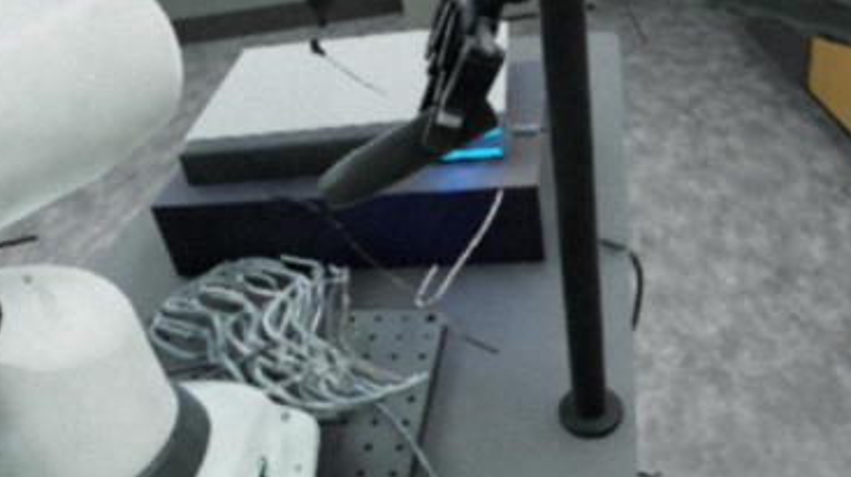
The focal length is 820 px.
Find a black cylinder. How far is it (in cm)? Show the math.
Pixel: (360, 184)
Endpoints: (394, 127), (418, 171)
Size in pixels = √((418 − 394)² + (171 − 127)²) = 50 px
True size ≈ 3.9 cm
Distance = focal length × true size / size in pixels = 820 × 3.9 / 50 = 64.0 cm
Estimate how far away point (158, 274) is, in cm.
90.8
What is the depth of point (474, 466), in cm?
63.2
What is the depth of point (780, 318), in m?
2.133
